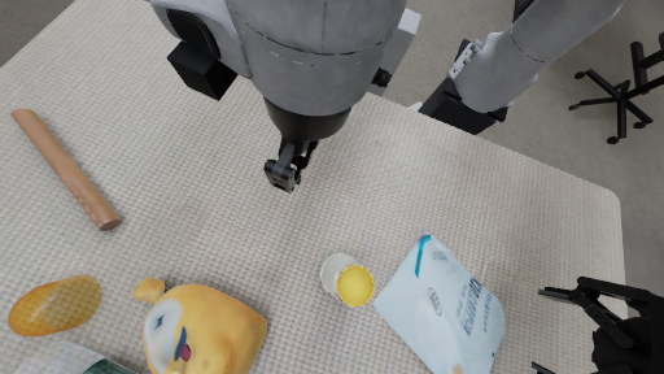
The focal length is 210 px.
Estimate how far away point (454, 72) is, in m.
0.542
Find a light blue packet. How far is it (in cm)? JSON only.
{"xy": [451, 330], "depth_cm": 36.4}
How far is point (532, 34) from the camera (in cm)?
37.3
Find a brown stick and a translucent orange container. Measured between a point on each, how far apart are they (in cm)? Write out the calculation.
Brown stick: pixel (23, 118), depth: about 35.1 cm
Translucent orange container: pixel (53, 307), depth: about 27.4 cm
Gap in the image plane: about 31.6 cm
Depth gap = 35.1 - 27.4 = 7.7 cm
Total distance = sqrt(gap in the image plane^2 + depth gap^2) = sqrt(31.6^2 + 7.7^2) = 32.5 cm
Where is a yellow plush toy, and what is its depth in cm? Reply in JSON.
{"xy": [206, 336], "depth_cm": 24.9}
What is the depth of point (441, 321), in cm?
36.7
